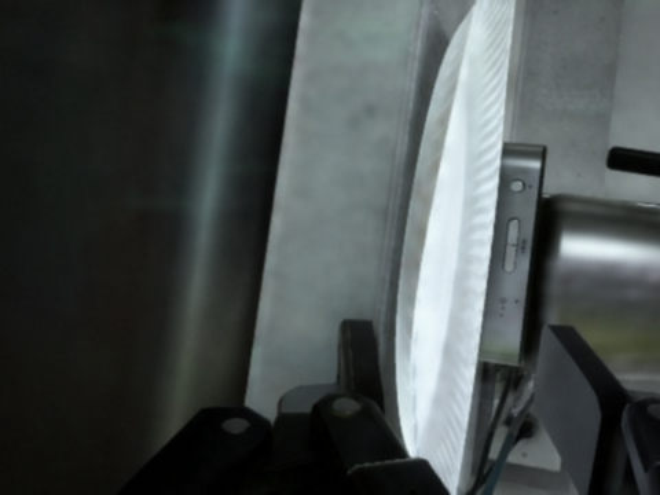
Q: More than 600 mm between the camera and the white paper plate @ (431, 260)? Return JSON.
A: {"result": false}
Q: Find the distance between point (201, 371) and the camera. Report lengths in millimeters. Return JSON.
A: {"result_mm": 225}
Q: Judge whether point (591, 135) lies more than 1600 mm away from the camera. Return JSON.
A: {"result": false}
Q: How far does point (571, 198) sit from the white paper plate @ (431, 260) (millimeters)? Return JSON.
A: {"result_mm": 368}
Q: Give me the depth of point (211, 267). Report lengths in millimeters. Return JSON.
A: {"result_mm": 228}
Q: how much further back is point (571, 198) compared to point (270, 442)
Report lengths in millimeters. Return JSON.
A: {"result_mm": 469}
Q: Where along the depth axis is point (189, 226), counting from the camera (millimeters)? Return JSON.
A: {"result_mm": 231}
